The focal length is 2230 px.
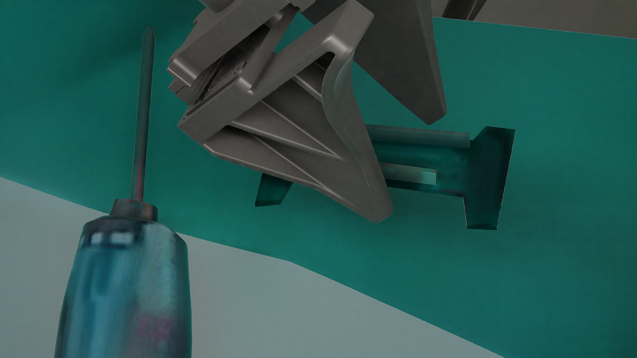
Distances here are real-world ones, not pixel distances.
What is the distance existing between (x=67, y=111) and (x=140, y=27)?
5.3 centimetres

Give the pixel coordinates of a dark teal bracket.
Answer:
(413,166)

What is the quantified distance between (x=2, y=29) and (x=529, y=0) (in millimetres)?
1050

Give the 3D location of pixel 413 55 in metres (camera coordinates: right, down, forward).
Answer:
(0.036, -0.046, 0.837)

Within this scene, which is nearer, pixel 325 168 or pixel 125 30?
pixel 325 168

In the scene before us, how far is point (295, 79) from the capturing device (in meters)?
0.762

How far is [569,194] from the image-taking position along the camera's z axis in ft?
3.208

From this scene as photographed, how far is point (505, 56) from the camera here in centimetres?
100.5

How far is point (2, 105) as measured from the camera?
101.0 centimetres

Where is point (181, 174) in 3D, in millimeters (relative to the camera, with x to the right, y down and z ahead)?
(-61, -2, 992)

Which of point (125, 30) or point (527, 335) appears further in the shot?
point (125, 30)

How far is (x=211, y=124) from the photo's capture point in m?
0.792

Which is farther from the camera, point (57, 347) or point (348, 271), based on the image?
point (348, 271)

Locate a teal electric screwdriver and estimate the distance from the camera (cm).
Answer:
(118, 253), 90.3 cm

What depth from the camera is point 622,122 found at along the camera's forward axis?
990 mm

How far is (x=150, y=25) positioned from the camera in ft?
3.352

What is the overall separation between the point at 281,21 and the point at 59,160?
24.3 cm

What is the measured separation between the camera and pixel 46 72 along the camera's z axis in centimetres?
101.5

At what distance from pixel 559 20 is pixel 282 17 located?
124.7 centimetres
